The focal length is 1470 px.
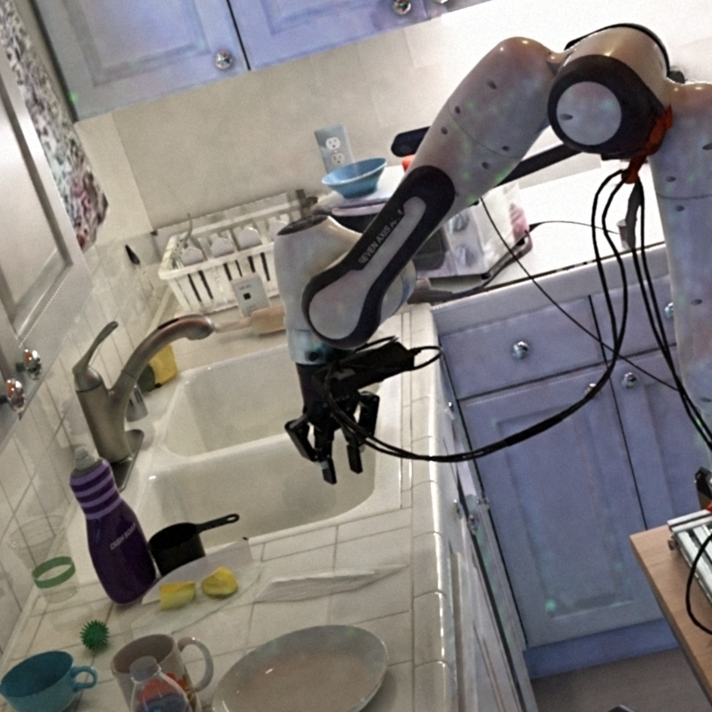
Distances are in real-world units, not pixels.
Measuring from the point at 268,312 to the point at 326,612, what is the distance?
1.143 metres

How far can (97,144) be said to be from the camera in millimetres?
3183

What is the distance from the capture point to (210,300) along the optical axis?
323.3 cm

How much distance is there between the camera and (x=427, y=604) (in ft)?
6.098

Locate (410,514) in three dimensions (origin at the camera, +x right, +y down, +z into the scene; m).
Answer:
(0.078, 0.226, 2.101)

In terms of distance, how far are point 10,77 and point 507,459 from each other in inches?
61.77

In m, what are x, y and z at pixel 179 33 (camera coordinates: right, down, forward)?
(-0.359, -0.655, 2.990)

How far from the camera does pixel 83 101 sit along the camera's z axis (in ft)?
10.002

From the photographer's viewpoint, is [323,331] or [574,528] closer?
[323,331]

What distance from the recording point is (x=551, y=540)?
3056 millimetres

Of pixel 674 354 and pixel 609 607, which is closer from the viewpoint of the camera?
pixel 674 354

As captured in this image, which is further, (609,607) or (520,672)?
(609,607)

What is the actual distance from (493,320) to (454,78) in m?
0.708

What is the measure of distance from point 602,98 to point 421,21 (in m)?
1.518

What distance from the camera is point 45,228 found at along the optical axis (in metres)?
1.689

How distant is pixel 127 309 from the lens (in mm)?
3090

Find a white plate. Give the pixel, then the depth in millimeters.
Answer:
[316,661], 1801 millimeters

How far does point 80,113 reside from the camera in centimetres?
305.9
